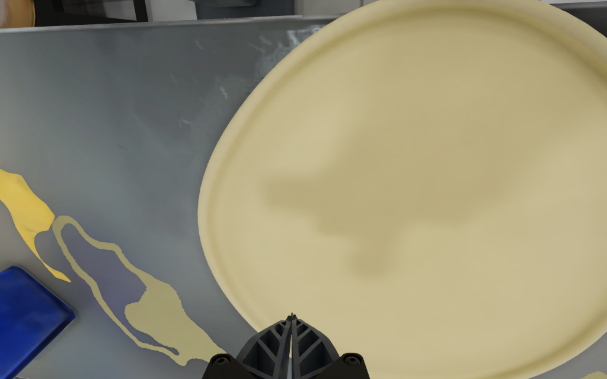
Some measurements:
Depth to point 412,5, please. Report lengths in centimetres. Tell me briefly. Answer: From where the picture was taken, point 412,5 is about 17.2cm away.
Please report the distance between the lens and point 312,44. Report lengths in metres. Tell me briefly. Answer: The range from the camera to point 312,44 is 0.189m.
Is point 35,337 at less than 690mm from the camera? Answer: Yes
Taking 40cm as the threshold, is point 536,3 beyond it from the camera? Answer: No
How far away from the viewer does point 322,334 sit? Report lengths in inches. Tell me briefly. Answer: Along the camera's viewing axis, point 322,334 is 5.1in out.
